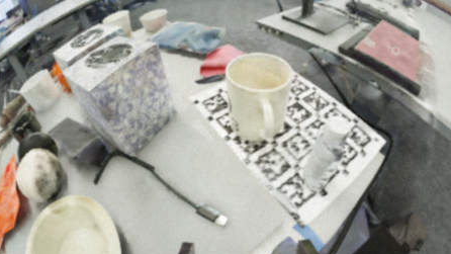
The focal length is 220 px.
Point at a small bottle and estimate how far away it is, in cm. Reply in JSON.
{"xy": [321, 171], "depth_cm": 21.6}
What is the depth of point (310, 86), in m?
0.381
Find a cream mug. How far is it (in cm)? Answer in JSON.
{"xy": [248, 101], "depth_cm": 25.2}
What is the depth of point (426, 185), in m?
0.930
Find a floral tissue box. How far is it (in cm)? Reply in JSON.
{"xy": [112, 84], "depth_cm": 21.6}
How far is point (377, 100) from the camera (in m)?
0.542
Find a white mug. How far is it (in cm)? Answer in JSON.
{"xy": [40, 97], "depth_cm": 35.6}
